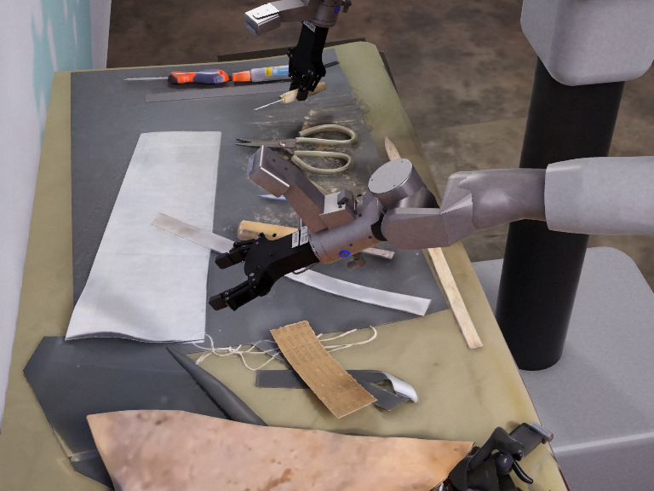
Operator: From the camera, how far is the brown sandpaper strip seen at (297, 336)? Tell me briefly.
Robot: It's 1.58 metres away.
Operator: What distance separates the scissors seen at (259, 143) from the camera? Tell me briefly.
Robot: Roughly 1.94 metres.
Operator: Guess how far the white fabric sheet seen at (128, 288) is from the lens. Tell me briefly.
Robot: 1.66 metres, roughly.
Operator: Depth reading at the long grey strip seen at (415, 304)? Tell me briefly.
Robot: Its depth is about 1.64 metres.
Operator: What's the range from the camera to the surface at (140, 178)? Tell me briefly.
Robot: About 1.86 metres from the camera.
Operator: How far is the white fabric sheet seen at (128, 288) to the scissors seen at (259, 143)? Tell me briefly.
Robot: Somewhere around 0.41 metres.
